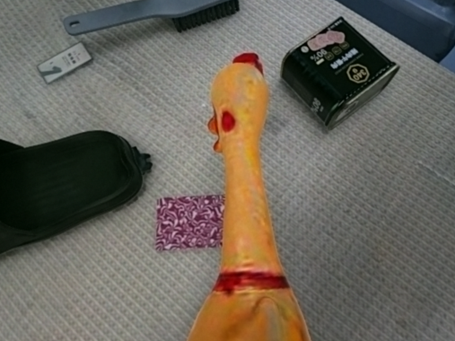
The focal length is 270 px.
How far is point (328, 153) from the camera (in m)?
0.315
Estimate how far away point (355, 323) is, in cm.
27.2
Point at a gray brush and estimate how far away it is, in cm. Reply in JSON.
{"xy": [196, 4], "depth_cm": 32.6}
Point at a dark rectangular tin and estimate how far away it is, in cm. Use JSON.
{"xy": [346, 76], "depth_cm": 28.3}
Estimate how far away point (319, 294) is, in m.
0.278
